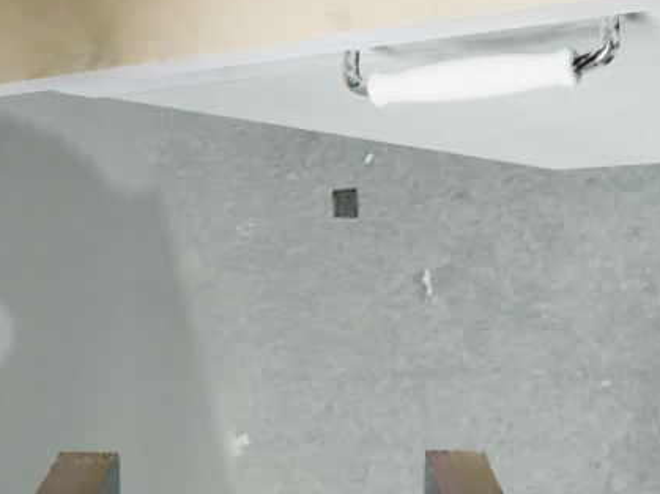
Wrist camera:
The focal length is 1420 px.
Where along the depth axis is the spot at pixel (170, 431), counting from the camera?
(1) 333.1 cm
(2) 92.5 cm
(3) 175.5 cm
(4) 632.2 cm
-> (3) 175.5 cm
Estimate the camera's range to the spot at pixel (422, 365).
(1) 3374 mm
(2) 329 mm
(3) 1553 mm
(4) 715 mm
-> (3) 1553 mm
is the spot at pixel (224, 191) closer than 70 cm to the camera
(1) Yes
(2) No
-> (2) No
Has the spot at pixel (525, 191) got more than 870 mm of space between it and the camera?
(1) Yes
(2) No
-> (1) Yes
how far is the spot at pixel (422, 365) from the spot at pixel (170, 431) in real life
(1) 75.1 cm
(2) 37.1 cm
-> (2) 37.1 cm
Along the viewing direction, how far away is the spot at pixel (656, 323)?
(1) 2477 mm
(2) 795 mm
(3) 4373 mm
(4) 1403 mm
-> (4) 1403 mm
